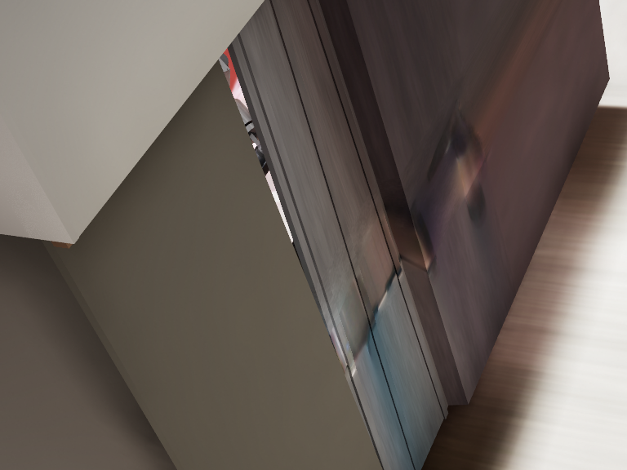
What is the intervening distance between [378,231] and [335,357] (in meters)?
0.476

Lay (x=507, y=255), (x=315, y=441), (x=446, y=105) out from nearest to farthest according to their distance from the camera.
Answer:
(x=315, y=441) → (x=446, y=105) → (x=507, y=255)

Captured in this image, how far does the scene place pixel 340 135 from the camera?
3549 millimetres

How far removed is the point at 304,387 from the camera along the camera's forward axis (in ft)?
11.468

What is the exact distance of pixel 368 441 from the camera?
12.878ft

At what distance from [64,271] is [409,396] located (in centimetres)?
200.2

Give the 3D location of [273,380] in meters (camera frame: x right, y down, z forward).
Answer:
(-0.117, 0.422, 3.326)

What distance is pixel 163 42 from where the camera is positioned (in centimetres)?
257.7

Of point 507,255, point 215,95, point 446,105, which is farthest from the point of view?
point 507,255

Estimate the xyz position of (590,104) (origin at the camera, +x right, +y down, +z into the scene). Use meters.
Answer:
(1.344, -0.631, 5.575)

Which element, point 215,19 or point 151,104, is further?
point 215,19

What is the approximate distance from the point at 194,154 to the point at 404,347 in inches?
60.31

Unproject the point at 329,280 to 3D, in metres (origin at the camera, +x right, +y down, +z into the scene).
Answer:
(0.050, 0.141, 3.585)

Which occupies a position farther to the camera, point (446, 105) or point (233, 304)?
point (446, 105)

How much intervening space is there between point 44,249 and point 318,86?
1.216m

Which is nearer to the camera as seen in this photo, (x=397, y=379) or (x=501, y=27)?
(x=397, y=379)

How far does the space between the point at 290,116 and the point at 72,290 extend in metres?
0.995

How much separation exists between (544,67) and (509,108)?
1.433ft

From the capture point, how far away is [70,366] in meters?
2.793

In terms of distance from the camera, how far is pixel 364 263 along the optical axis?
149.20 inches

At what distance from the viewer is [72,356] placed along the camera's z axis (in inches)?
108.24

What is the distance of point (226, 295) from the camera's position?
3068mm

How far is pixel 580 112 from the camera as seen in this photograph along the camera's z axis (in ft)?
17.875
